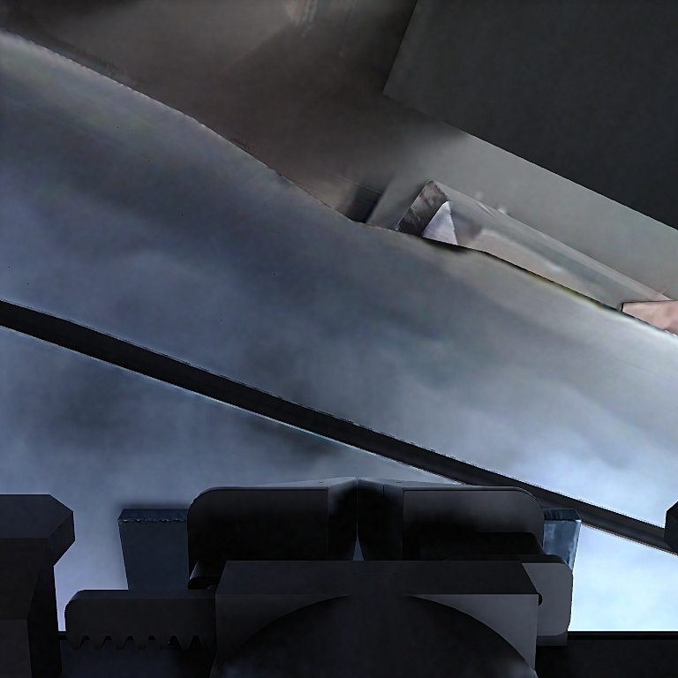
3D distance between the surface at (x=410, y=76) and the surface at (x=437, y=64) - 14.9 cm
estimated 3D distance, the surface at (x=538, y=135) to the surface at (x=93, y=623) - 17.0 cm
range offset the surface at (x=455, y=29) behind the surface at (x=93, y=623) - 31.2 cm
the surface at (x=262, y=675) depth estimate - 8.6 cm
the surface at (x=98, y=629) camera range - 11.6 cm
